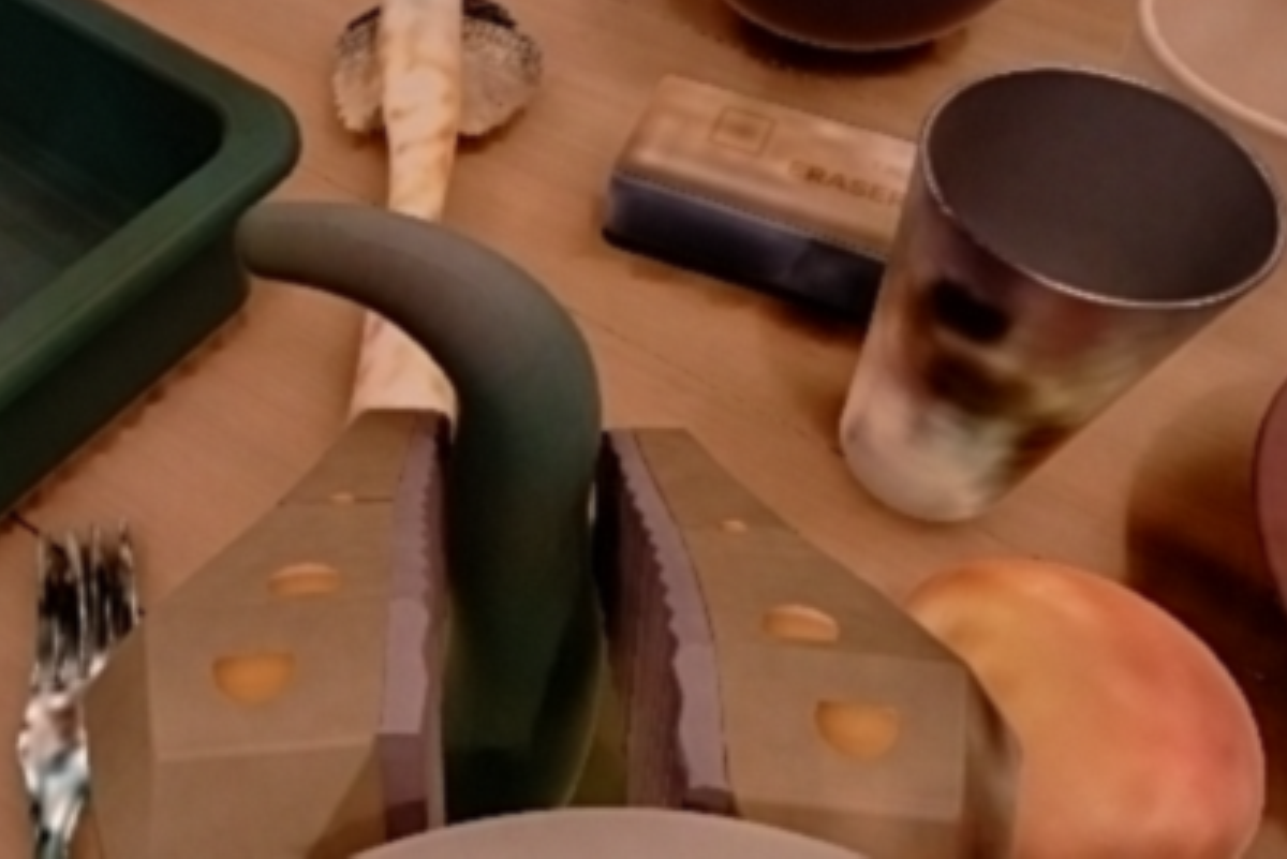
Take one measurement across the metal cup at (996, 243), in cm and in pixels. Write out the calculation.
Actual size ≈ 6.9 cm
Opposite edges: (917, 149), (1124, 395)
Size in pixels = √((1124 - 917)² + (395 - 149)²) = 322 px
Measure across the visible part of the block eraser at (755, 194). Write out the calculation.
Actual size ≈ 6.2 cm
Opposite edges: (731, 282), (782, 103)
Size in pixels = √((782 - 731)² + (282 - 103)²) = 186 px
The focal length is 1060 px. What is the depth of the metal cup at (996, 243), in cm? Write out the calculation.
Distance = focal length · actual size / size in pixels = 1060 · 6.9 / 322 = 22.7 cm
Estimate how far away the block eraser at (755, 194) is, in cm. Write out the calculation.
Distance = focal length · actual size / size in pixels = 1060 · 6.2 / 186 = 35.3 cm
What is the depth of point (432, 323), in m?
0.141
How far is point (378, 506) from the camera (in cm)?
12.6
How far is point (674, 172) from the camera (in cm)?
32.3
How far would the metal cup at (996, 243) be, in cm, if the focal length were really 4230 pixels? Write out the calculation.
Distance = focal length · actual size / size in pixels = 4230 · 6.9 / 322 = 90.6 cm
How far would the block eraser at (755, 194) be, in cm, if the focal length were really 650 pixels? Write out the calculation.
Distance = focal length · actual size / size in pixels = 650 · 6.2 / 186 = 21.7 cm
